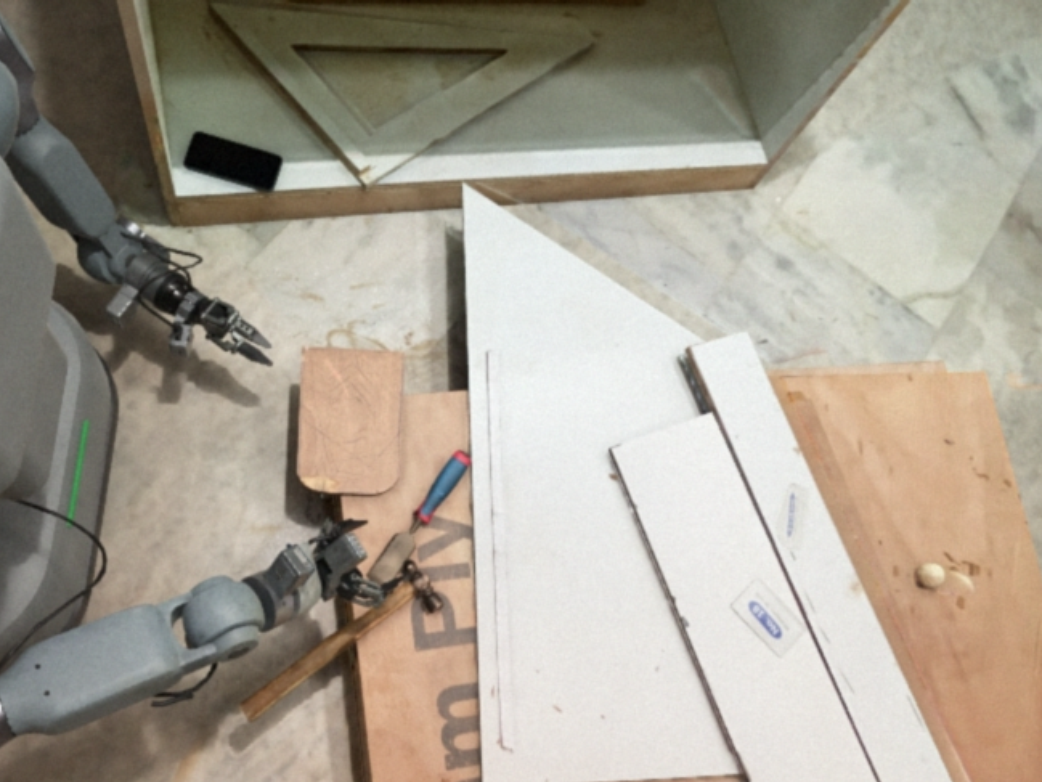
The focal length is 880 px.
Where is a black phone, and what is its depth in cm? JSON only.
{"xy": [259, 177], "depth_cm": 158.1}
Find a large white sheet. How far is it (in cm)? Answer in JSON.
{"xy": [582, 708], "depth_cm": 138.2}
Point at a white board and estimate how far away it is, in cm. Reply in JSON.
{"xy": [710, 524], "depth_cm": 149.3}
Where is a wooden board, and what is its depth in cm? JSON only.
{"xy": [339, 456], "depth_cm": 142.0}
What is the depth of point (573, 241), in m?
1.817
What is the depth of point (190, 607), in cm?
105.1
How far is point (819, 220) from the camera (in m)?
1.983
